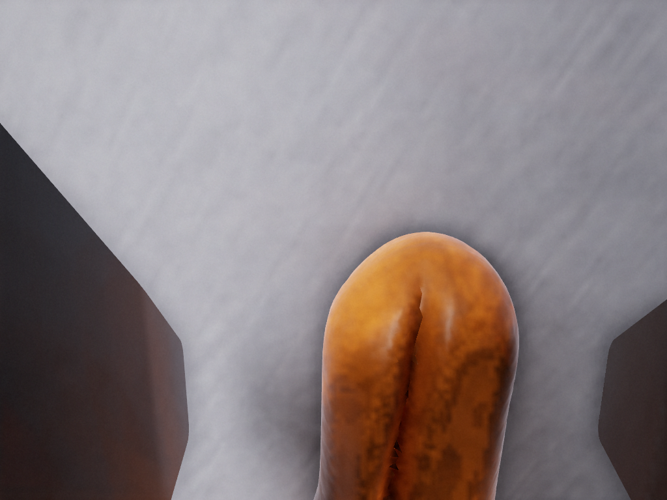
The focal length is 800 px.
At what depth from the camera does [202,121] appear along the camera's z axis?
8.4 centimetres

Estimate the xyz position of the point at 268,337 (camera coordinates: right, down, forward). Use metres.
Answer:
(-0.008, 0.010, 0.096)

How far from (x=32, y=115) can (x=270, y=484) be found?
56 mm

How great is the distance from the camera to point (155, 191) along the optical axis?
0.09m

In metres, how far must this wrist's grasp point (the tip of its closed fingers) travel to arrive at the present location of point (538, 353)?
0.02

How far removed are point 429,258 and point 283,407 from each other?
0.04m

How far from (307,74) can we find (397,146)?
0.48 inches

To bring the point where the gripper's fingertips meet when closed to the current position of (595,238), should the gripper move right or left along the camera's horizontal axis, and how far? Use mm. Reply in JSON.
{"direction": "right", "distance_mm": 23}

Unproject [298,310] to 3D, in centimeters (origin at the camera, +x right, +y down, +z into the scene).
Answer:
(-0.4, 0.7, 9.4)

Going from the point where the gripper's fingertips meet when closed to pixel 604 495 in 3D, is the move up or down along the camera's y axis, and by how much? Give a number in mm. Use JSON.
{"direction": "down", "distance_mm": 19}

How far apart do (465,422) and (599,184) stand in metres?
0.03

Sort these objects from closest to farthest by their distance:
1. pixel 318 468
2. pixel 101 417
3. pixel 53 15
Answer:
1. pixel 101 417
2. pixel 53 15
3. pixel 318 468

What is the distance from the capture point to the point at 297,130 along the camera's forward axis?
8.4 centimetres

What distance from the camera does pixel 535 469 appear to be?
10.6 centimetres

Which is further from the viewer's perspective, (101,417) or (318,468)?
(318,468)

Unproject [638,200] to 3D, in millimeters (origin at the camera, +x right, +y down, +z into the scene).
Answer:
(34, -5, 89)

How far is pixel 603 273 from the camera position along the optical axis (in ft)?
0.30

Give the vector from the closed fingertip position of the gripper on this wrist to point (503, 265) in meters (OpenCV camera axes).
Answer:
(0.013, -0.012, 0.007)

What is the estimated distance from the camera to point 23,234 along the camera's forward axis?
43 mm

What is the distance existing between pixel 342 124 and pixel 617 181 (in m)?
0.03

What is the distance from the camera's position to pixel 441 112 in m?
0.08

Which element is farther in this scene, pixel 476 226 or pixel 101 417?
pixel 476 226

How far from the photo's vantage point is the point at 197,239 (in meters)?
0.09

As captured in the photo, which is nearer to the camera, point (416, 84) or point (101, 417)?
point (101, 417)

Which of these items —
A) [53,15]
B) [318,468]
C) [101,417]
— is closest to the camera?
[101,417]

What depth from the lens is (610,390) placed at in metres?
0.08
